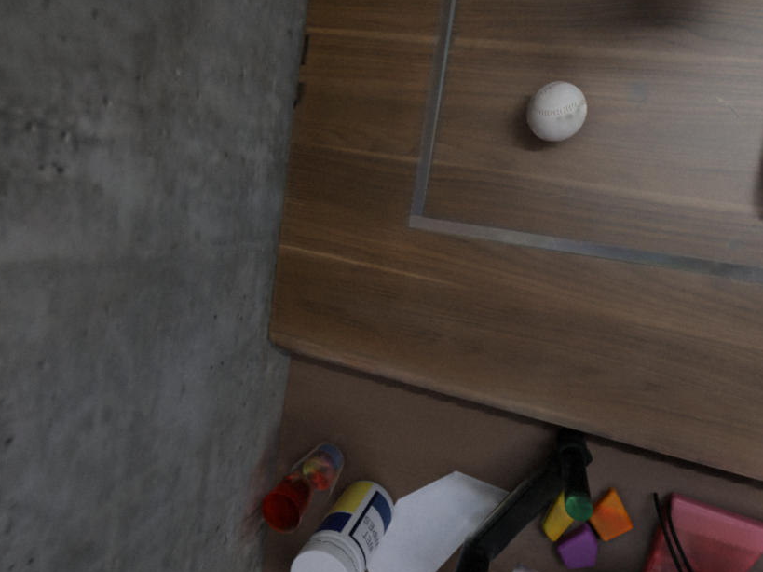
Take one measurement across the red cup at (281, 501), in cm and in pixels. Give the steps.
Physical span: about 7.3 cm
Edges: (267, 494), (304, 512)
Span in pixels = sqrt((304 - 267)^2 + (512 - 494)^2) = 41 px
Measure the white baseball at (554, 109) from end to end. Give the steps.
Physical span: about 7.2 cm
Edges: (536, 91), (576, 131)
Span in pixels = sqrt((576 - 536)^2 + (131 - 91)^2) = 57 px
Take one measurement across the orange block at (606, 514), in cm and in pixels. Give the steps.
Physical span: about 6.0 cm
Edges: (591, 523), (624, 506)
Span in pixels = sqrt((624 - 591)^2 + (523 - 506)^2) = 37 px
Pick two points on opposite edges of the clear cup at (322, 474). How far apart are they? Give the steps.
Physical span: about 7.7 cm
Edges: (306, 454), (333, 488)
Span in pixels = sqrt((333 - 306)^2 + (488 - 454)^2) = 43 px
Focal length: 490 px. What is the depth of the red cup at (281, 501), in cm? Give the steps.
Distance from the camera = focal length * physical span / span in pixels = 490 * 7.3 / 41 = 87.2 cm
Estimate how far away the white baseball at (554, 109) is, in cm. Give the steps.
Distance from the camera = focal length * physical span / span in pixels = 490 * 7.2 / 57 = 61.9 cm
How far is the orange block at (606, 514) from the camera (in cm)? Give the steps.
Distance from the camera = focal length * physical span / span in pixels = 490 * 6.0 / 37 = 79.5 cm
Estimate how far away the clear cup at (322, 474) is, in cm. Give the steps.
Distance from the camera = focal length * physical span / span in pixels = 490 * 7.7 / 43 = 87.7 cm
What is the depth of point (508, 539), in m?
0.799
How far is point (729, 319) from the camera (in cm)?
64.2
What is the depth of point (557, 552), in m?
0.862
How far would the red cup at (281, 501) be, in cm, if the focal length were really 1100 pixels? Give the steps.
Distance from the camera = focal length * physical span / span in pixels = 1100 * 7.3 / 41 = 195.9 cm
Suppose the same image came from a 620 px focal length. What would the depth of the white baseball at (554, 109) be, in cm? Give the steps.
Distance from the camera = focal length * physical span / span in pixels = 620 * 7.2 / 57 = 78.3 cm
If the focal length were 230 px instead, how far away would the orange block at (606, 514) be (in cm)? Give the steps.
Distance from the camera = focal length * physical span / span in pixels = 230 * 6.0 / 37 = 37.3 cm
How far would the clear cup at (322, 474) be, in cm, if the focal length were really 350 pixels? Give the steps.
Distance from the camera = focal length * physical span / span in pixels = 350 * 7.7 / 43 = 62.7 cm
